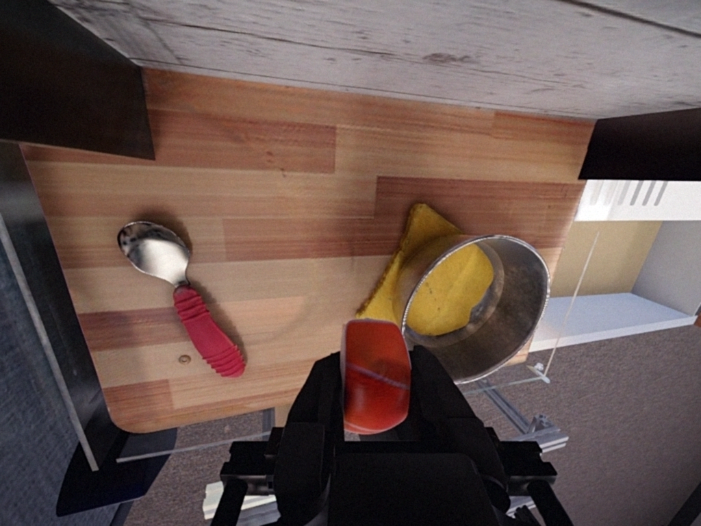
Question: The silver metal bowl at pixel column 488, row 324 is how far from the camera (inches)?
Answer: That's 9.4 in.

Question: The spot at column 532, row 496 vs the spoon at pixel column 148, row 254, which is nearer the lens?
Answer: The spot at column 532, row 496 is nearer the lens.

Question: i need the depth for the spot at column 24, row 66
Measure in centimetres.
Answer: Its depth is about 7.3 cm.

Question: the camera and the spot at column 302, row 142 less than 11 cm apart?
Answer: no

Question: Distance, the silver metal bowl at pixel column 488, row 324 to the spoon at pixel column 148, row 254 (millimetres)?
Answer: About 260 mm.

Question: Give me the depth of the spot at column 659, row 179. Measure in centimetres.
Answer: Depth: 19.1 cm.

